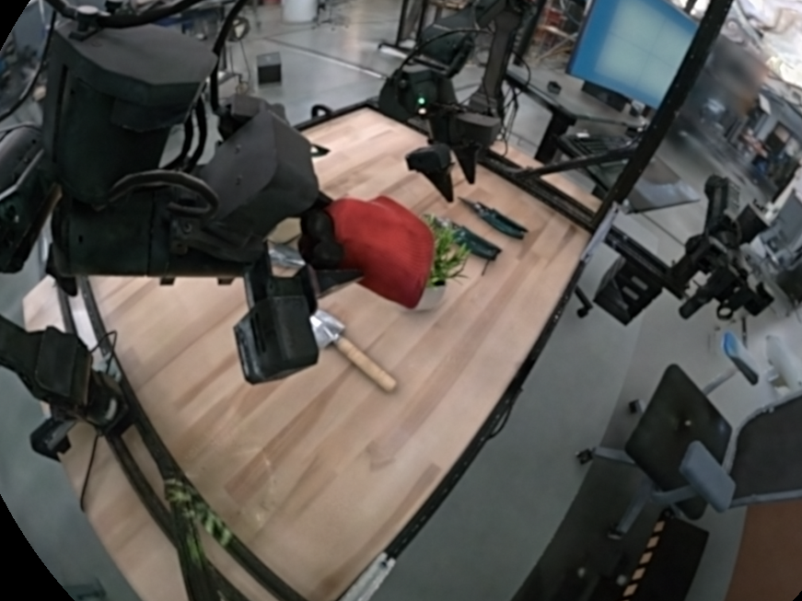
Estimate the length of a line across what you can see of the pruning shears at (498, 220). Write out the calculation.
True size ≈ 16.0 cm
Edges: (459, 196), (524, 237)
Size in pixels = √((524 − 459)² + (237 − 196)²) = 77 px
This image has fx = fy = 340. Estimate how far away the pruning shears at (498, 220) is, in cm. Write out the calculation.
Depth = focal length × true size / size in pixels = 340 × 16.0 / 77 = 70.6 cm
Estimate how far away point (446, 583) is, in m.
0.83
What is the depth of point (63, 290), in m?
0.11
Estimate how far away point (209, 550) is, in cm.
23.0
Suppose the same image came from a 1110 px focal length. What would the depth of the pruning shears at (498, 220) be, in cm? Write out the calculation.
Depth = focal length × true size / size in pixels = 1110 × 16.0 / 77 = 230.6 cm
